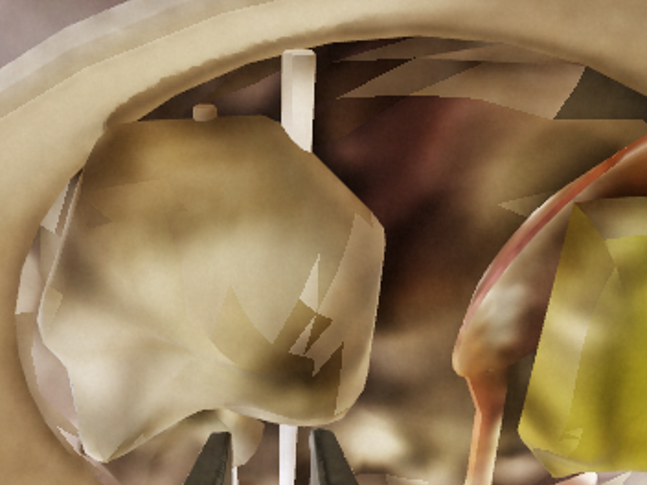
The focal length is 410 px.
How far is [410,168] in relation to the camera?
8.2 cm

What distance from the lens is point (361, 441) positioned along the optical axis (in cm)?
13.3

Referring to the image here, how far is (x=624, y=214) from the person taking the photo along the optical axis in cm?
7.4

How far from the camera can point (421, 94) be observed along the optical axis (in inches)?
2.96

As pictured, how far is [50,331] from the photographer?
0.065 meters

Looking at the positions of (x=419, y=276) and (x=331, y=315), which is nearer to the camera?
(x=331, y=315)

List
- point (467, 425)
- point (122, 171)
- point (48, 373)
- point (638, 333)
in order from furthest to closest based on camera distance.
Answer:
1. point (467, 425)
2. point (48, 373)
3. point (638, 333)
4. point (122, 171)

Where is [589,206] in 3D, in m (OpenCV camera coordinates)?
(0.043, -0.007, 0.075)

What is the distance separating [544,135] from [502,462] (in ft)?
0.339

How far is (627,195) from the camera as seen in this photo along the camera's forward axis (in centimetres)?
7.7

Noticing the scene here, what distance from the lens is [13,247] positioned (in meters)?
0.081

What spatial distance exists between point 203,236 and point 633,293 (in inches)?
2.86

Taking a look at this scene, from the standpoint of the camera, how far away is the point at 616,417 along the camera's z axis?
101 millimetres

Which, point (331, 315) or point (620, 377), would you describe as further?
point (620, 377)

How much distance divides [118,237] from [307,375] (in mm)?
36

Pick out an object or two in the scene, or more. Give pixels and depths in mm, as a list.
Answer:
- spoon (500,291): 96 mm
- pale beige chunk (188,315): 56 mm
- chopstick (298,125): 71 mm
- yellow peelings (629,399): 99 mm

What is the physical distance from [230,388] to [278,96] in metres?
0.053

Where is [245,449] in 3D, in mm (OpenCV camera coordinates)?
(-22, 54, 111)
